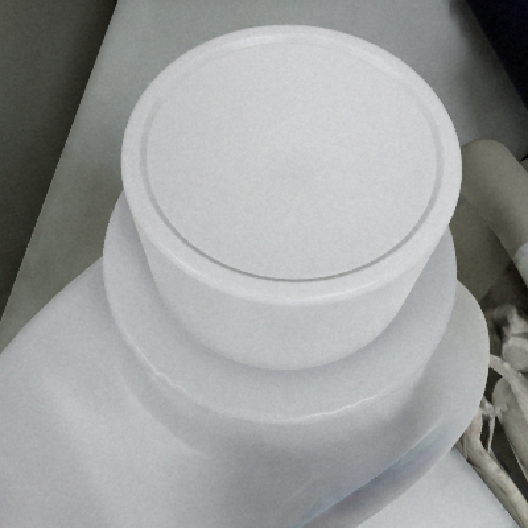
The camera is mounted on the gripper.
What lateral correction lines the TCP up with the surface at (334, 415)? (Unit: cm) Use signs: + is right.
Answer:
+0.6
How far do I shift left or right to line up with the surface at (477, 280)? (Unit: cm) Count right as positive.
Answer:
+12.7
How far does the camera sit from the surface at (334, 415)? (Unit: cm)
Answer:
9.0
